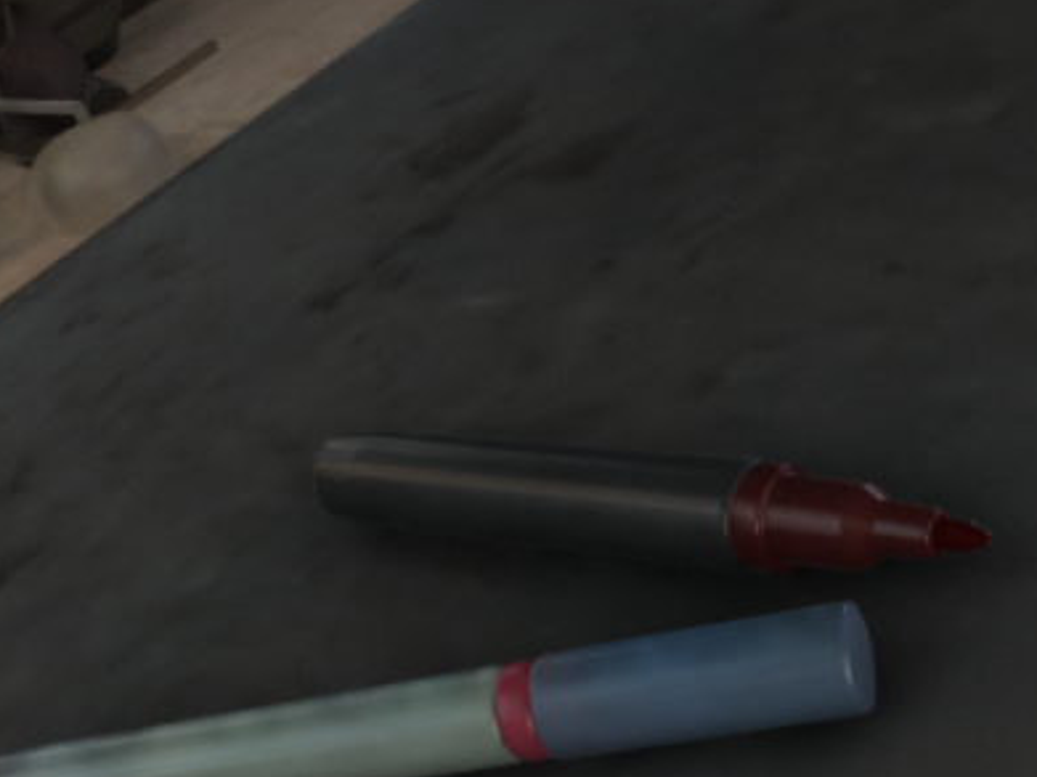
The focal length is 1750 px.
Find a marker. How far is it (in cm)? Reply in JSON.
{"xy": [136, 773], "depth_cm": 24.7}
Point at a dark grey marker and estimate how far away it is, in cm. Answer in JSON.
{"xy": [775, 529], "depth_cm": 23.2}
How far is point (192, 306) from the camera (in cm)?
41.4
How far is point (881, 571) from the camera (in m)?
0.234
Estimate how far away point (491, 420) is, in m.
0.311
